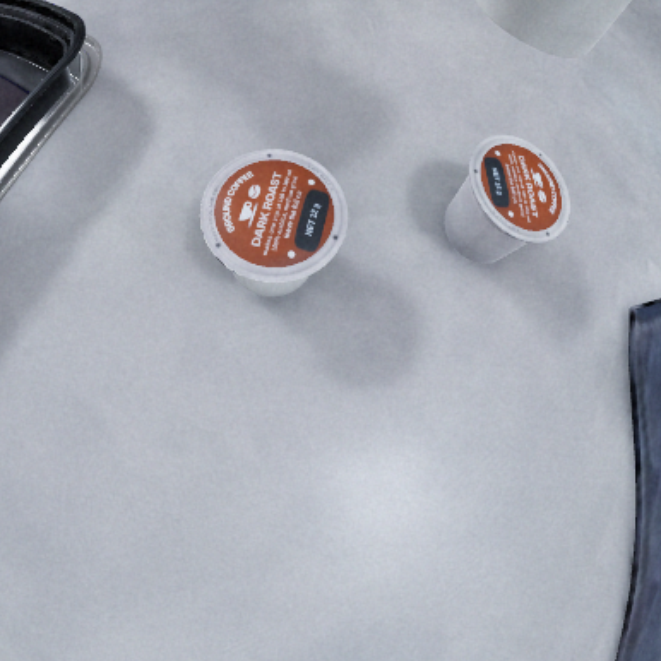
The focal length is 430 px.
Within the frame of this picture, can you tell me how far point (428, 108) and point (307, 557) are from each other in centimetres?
23.1

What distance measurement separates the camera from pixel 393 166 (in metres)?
0.199

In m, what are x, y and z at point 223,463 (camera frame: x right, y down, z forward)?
(-0.041, 0.055, 0.163)

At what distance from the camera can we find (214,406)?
6.56 inches

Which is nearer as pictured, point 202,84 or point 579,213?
point 202,84

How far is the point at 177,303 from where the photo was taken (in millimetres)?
171

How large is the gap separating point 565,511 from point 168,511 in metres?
0.183

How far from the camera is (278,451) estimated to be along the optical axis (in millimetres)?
168

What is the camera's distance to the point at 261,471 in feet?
0.541

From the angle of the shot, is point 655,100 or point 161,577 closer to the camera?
point 161,577

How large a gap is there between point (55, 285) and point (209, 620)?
0.163 meters

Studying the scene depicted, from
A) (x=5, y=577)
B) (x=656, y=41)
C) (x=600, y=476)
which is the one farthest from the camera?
(x=656, y=41)

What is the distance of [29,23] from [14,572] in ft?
0.951

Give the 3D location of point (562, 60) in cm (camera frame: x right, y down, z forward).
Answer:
(18.4, -19.0, 24.3)

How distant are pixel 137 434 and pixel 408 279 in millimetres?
134

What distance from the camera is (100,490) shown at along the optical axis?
0.500 ft

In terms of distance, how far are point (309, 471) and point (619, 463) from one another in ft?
0.545

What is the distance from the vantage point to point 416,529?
0.170 metres

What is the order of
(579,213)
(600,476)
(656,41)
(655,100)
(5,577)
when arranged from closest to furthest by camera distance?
(5,577)
(600,476)
(579,213)
(655,100)
(656,41)

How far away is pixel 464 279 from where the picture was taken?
0.194 m

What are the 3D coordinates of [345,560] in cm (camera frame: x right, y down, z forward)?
(0.8, 9.8, 16.3)

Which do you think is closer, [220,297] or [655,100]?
[220,297]

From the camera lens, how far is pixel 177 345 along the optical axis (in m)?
0.168
